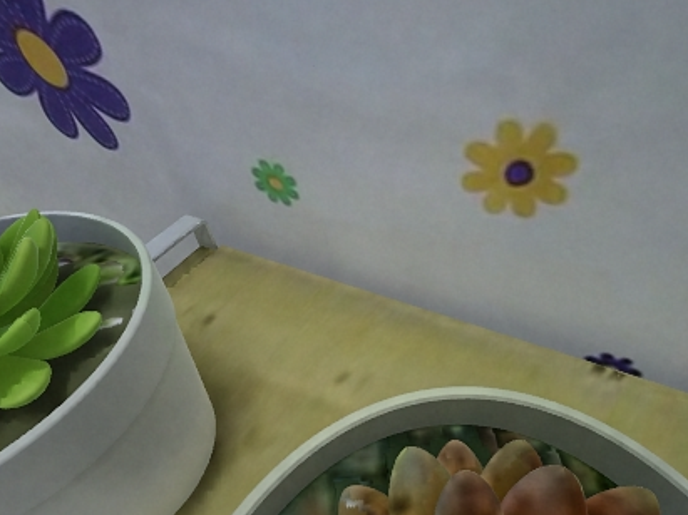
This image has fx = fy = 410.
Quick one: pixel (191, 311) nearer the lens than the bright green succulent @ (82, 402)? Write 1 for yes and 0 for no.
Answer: 0
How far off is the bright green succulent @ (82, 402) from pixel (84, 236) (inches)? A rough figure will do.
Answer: approximately 3 inches
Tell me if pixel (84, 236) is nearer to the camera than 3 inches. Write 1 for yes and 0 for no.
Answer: 0
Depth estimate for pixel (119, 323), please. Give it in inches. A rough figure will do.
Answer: approximately 5 inches
